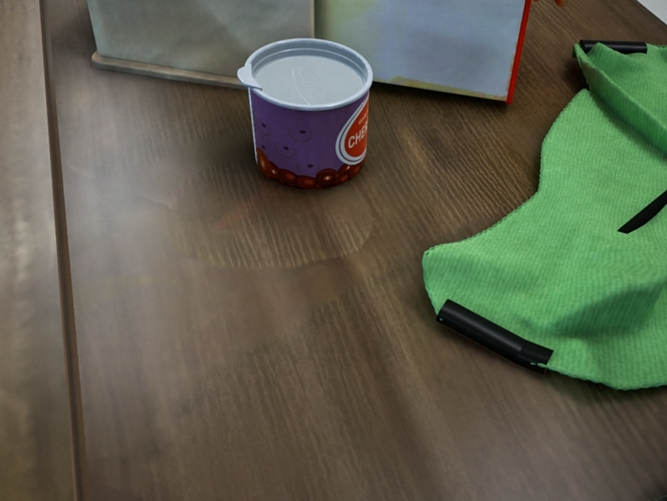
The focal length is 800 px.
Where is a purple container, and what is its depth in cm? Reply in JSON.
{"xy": [337, 134], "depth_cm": 39.9}
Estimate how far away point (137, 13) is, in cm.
47.7
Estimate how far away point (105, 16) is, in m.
0.484
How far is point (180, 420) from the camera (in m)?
0.318
